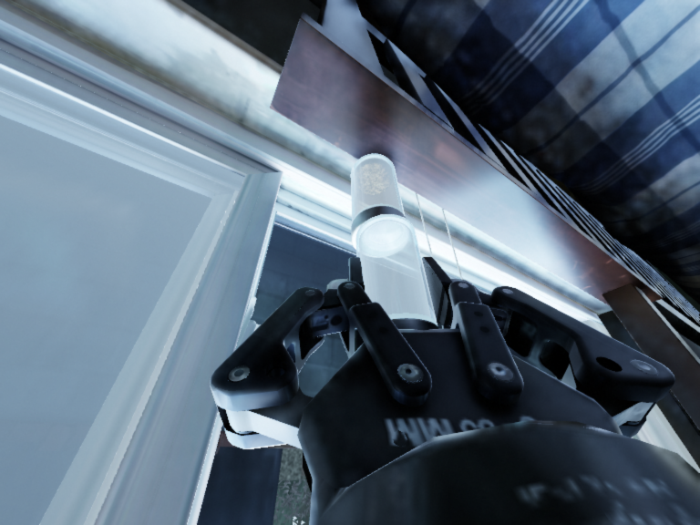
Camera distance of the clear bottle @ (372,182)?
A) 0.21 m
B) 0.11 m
A) 0.21 m
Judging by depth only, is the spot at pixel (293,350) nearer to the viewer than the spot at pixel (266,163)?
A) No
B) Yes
B) Yes
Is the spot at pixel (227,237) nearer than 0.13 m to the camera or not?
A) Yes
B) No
B) No
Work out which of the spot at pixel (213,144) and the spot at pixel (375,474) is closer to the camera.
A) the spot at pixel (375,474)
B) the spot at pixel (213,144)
A) the spot at pixel (375,474)
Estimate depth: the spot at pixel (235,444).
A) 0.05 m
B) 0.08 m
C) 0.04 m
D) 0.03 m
B) 0.08 m
